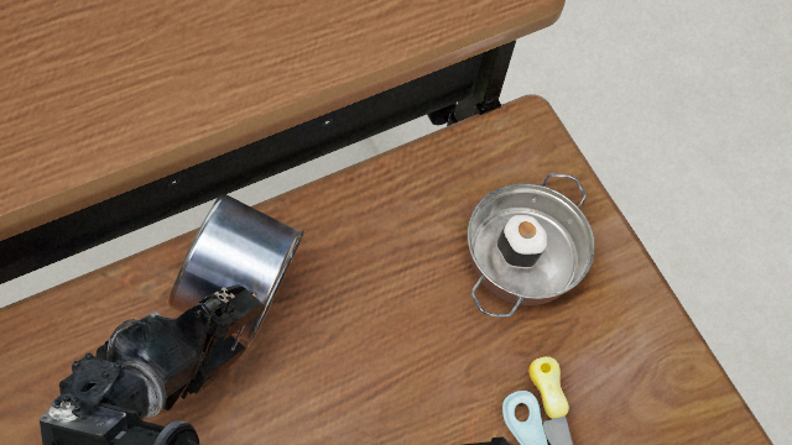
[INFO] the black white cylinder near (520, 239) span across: 4 centimeters
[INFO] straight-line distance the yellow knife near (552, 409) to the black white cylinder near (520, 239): 14 centimeters
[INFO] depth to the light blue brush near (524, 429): 111 centimeters
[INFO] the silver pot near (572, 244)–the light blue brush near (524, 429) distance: 17 centimeters
